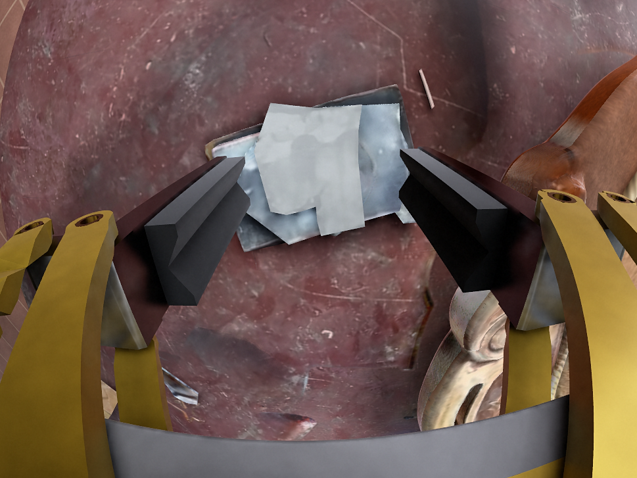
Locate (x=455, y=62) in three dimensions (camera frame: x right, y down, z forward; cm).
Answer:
(8.0, -10.4, 16.0)

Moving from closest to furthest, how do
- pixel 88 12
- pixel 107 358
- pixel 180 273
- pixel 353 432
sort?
pixel 180 273, pixel 88 12, pixel 107 358, pixel 353 432

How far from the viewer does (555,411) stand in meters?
0.02

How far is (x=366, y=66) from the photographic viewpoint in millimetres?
163

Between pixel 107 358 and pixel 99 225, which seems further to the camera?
pixel 107 358

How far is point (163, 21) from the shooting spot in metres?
0.15

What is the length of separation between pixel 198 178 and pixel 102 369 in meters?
0.30

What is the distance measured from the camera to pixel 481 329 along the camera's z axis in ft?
0.47

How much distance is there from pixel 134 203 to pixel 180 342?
120 millimetres

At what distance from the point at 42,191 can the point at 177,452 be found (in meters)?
0.27

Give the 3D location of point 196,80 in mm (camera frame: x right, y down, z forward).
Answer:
(-71, -91, 164)

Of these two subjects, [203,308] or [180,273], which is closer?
[180,273]

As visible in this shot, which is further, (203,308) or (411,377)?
(411,377)

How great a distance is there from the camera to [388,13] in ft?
0.49

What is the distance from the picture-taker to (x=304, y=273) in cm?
21.7

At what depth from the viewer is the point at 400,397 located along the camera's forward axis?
27.5 centimetres

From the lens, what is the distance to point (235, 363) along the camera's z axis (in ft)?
0.83

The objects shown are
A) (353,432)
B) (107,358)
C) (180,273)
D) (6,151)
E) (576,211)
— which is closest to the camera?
(576,211)

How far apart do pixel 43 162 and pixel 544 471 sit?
28.6 centimetres

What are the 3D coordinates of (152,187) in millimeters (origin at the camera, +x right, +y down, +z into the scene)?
(-107, -33, 190)

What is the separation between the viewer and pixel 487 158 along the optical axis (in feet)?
0.60

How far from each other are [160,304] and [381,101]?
0.15 m

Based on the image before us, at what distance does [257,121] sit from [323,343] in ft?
0.55
